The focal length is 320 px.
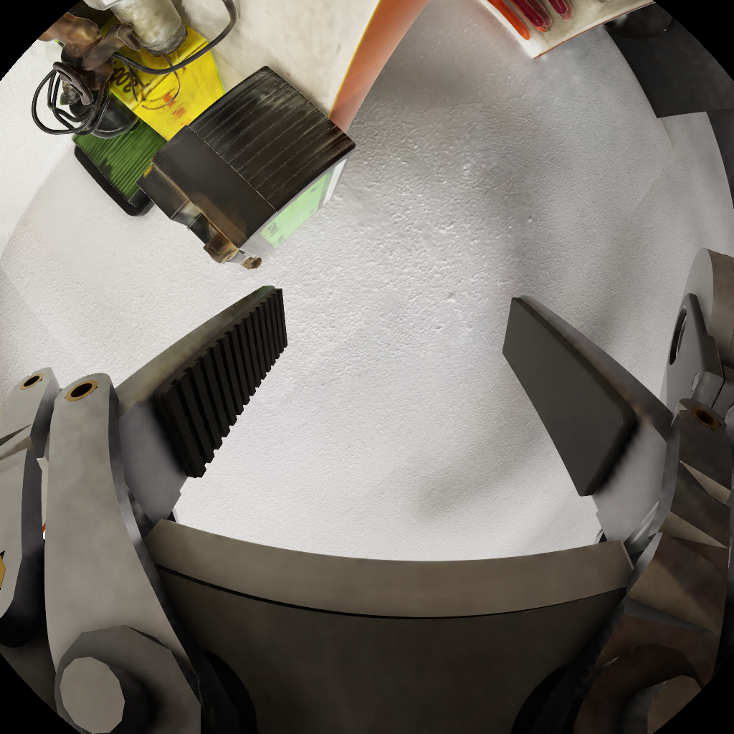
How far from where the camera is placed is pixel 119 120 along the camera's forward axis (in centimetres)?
13.1

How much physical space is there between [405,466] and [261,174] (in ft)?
1.252

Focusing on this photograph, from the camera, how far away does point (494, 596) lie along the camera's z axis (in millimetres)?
19

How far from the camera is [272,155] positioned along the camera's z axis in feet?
0.400

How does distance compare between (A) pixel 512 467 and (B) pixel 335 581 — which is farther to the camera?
(A) pixel 512 467

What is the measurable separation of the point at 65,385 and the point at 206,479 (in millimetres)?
223

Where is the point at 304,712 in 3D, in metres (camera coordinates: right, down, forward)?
(-0.004, 0.022, 0.011)

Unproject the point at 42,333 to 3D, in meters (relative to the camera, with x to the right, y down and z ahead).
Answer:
(-0.392, -0.040, 0.244)

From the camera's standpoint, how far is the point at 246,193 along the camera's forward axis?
0.408ft

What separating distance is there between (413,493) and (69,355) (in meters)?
0.495

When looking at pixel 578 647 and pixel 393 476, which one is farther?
pixel 393 476

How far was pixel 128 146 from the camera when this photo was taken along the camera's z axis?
7.59 inches

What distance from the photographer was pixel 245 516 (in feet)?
1.264

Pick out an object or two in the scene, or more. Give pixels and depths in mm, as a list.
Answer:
- black coiled cable [101, 123]: 123 mm
- black battery [213, 165]: 116 mm

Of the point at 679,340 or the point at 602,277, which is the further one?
the point at 602,277

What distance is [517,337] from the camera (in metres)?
0.088

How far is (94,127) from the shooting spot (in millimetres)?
116
